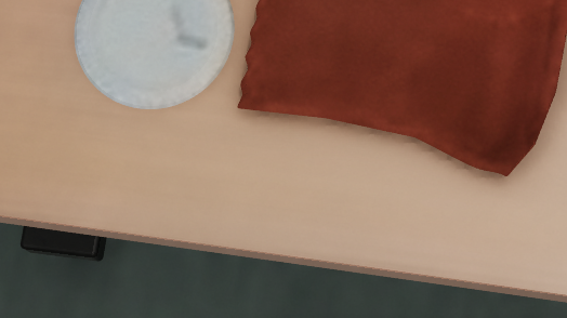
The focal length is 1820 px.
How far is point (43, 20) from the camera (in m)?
0.889
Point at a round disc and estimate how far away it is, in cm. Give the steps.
Pixel: (182, 34)
Edge pixels: (74, 30), (234, 30)
Apparent size = 234 - 74 = 160 px
True size ~ 7.9 cm
Depth = focal length * true size / apparent size = 1820 * 7.9 / 160 = 89.9 cm
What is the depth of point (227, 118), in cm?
86.7
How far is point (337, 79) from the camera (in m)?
0.859
